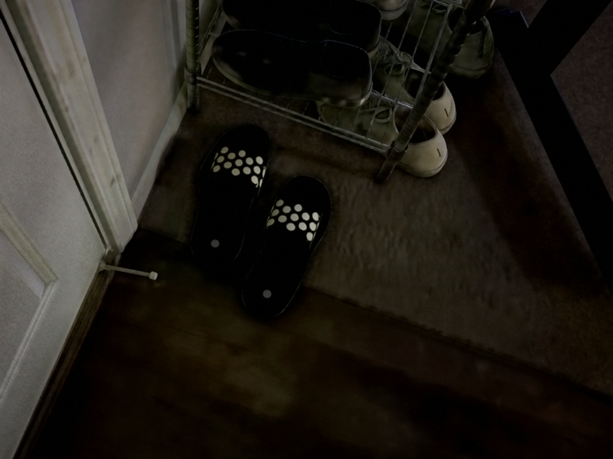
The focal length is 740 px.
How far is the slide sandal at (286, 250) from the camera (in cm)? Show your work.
Physical span ~ 28.8 cm
Edges: (260, 316), (315, 178)
Apparent span = sqrt((315 - 260)**2 + (316 - 178)**2) = 149 px
Distance = focal length * physical span / apparent span = 740 * 28.8 / 149 = 143.0 cm
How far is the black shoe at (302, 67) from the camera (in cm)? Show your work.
Physical span ~ 28.5 cm
Edges: (211, 53), (372, 79)
Apparent span = sqrt((372 - 211)**2 + (79 - 53)**2) = 163 px
Distance = focal length * physical span / apparent span = 740 * 28.5 / 163 = 129.4 cm
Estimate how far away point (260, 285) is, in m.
1.327
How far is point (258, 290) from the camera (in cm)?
132.3
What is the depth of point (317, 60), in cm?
124.9
